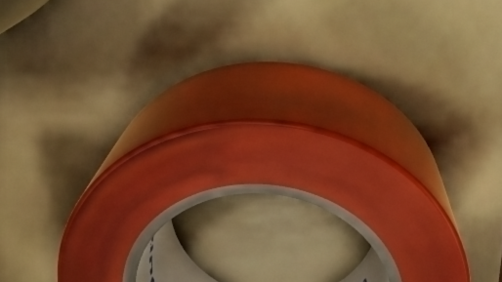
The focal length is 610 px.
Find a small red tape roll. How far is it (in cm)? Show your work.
Position in the image: (315, 128)
Edge pixels: (94, 176), (440, 176)
Apparent size = 440 - 94 = 346 px
Real size ≈ 4.2 cm
Depth = focal length * real size / apparent size = 610 * 4.2 / 346 = 7.4 cm
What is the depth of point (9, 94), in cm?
9.1
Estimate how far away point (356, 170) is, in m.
0.07
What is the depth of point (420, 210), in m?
0.07
